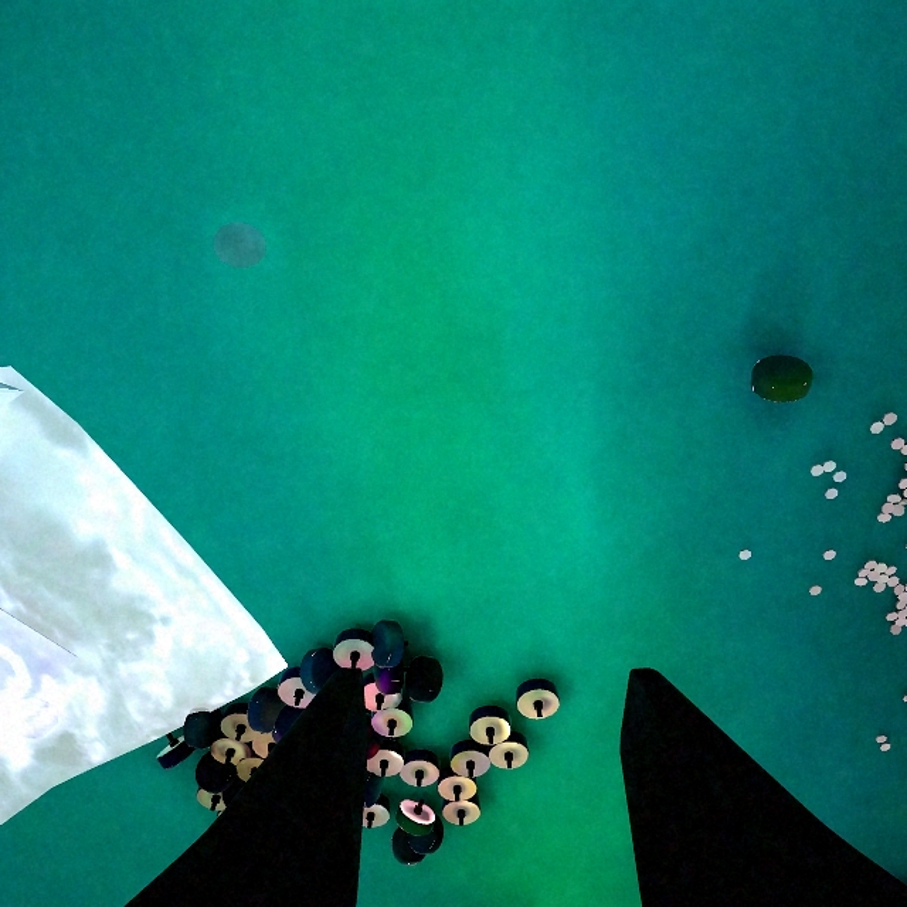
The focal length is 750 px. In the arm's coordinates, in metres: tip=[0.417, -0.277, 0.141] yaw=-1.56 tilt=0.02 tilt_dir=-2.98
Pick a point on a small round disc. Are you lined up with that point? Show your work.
Small round disc: at (413, 814)
Where the gripper would land: (482, 513)
Gap right in the picture ≈ -0.015 m
Gap up in the picture ≈ -0.076 m
Picture right, in the arm's axes = (cos(yaw), sin(yaw)) = (cos(-1.56), sin(-1.56)) = (0.011, -1.000)
Picture up, in the arm's axes = (-sin(yaw), cos(yaw)) = (1.000, 0.011)
Move = gap right * picture right + gap up * picture up = -0.015 * (0.011, -1.000) + (-0.076) * (1.000, 0.011) = (-0.076, 0.014) m
Target = tip + move = (0.417, -0.277) + (-0.076, 0.014) = (0.341, -0.263) m
Distance to move = sqrt((-0.076)^2 + 0.014^2) = 0.077 m
Lined up (within 0.02 m)? 0.077 >= 0.02, so no
